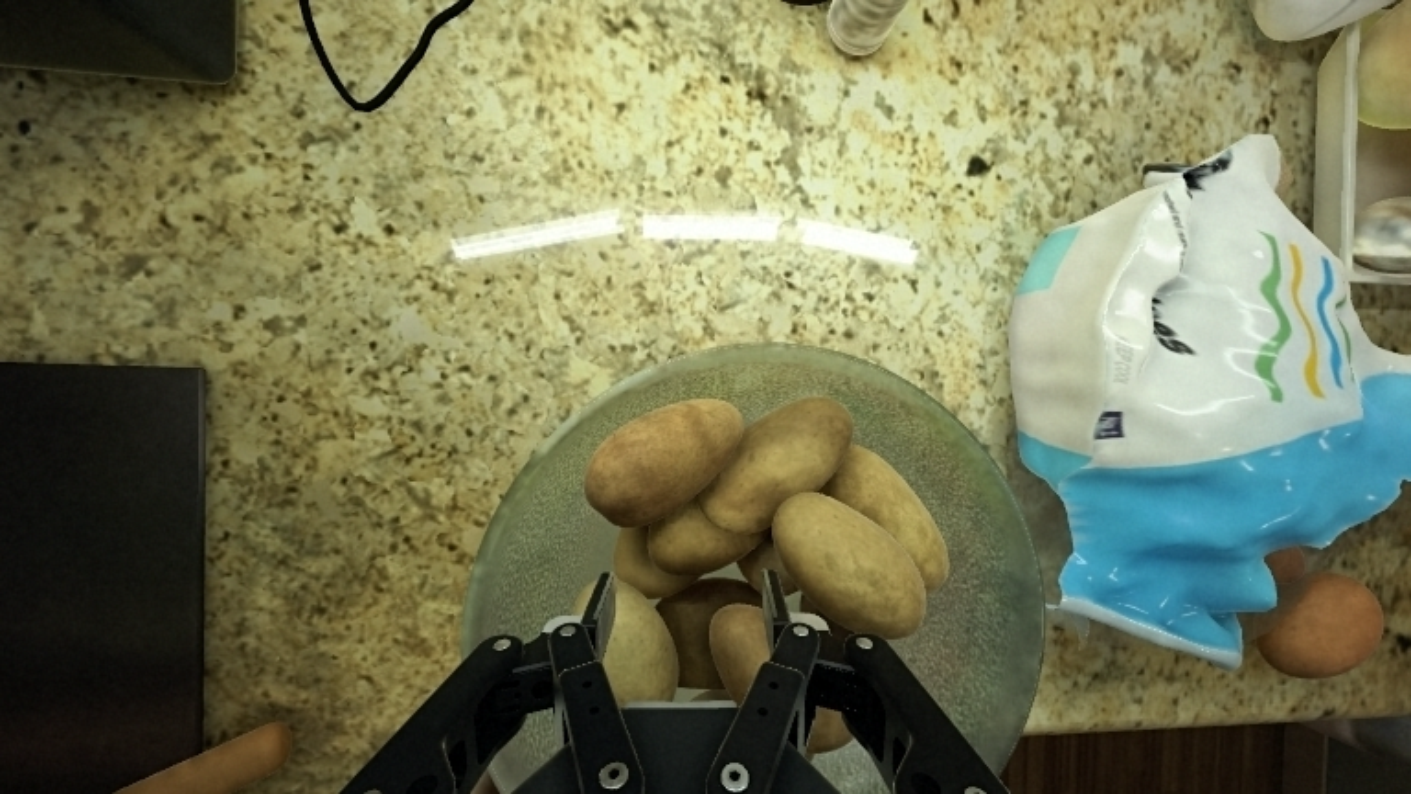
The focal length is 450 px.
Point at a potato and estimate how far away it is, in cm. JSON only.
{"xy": [761, 460], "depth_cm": 23.2}
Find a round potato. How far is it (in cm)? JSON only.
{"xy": [1340, 638], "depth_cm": 31.5}
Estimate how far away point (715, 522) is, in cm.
24.0
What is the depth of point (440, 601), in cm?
30.3
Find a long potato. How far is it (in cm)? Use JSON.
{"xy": [662, 476], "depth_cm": 21.3}
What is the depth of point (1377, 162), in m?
0.363
